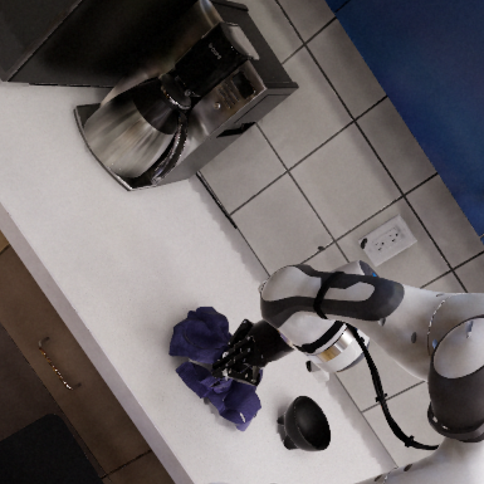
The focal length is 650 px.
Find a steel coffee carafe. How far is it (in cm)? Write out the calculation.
Pixel: (147, 128)
Edge pixels: (118, 95), (174, 165)
Apparent span = √((174 − 118)² + (165 − 95)²) = 90 px
Actual span ≈ 17.8 cm
Distance from the camera = focal length × actual span / apparent span = 650 × 17.8 / 90 = 128.6 cm
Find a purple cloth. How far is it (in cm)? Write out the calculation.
Pixel: (196, 341)
Edge pixels: (187, 314), (242, 432)
Apparent span = √((242 − 187)² + (432 − 314)²) = 130 px
Actual span ≈ 25.4 cm
Distance from the camera = focal length × actual span / apparent span = 650 × 25.4 / 130 = 127.0 cm
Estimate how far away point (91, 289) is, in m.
1.13
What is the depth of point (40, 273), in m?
1.08
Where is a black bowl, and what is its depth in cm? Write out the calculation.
Pixel: (308, 424)
Edge pixels: (296, 398), (311, 452)
Apparent span = √((311 − 296)² + (452 − 398)²) = 56 px
Actual span ≈ 11.3 cm
Distance from the camera = focal length × actual span / apparent span = 650 × 11.3 / 56 = 131.2 cm
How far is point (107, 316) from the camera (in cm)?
113.2
